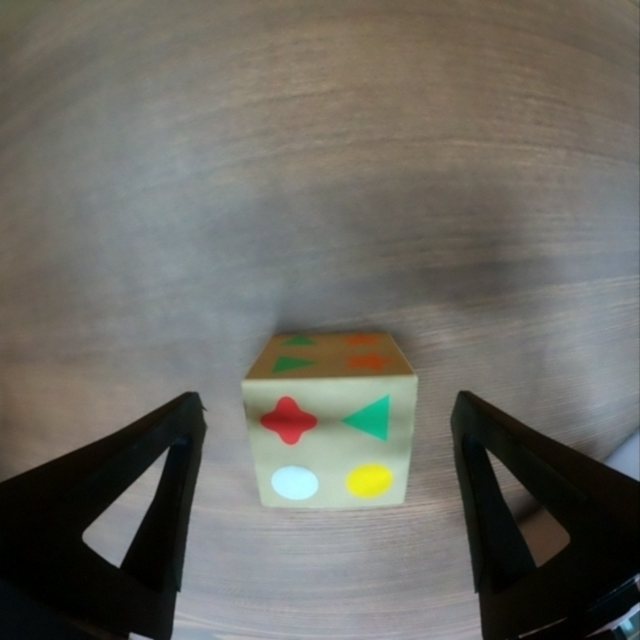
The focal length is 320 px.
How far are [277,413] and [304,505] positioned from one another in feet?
0.123

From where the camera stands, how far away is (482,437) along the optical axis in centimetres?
7.2

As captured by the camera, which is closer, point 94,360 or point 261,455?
point 261,455

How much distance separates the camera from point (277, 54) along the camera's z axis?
0.347ft

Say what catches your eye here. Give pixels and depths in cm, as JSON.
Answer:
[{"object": "cream toy cube", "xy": [340, 447], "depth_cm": 8.8}]

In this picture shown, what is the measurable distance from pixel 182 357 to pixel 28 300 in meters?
0.117

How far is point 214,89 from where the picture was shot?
0.110 metres

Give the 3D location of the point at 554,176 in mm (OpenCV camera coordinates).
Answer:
(113, -69, 113)

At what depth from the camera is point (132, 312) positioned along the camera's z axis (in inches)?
5.26

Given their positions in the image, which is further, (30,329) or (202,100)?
(30,329)

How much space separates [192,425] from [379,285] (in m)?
0.088

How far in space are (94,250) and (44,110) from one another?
10.9 cm

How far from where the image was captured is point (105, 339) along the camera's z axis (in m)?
0.137

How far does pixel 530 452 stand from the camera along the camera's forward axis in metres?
0.052

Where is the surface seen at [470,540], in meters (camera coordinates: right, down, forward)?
(0.044, 0.065, 0.070)

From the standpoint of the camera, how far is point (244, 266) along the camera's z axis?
12.8cm

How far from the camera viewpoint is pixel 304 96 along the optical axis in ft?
0.364

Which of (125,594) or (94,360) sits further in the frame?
(94,360)
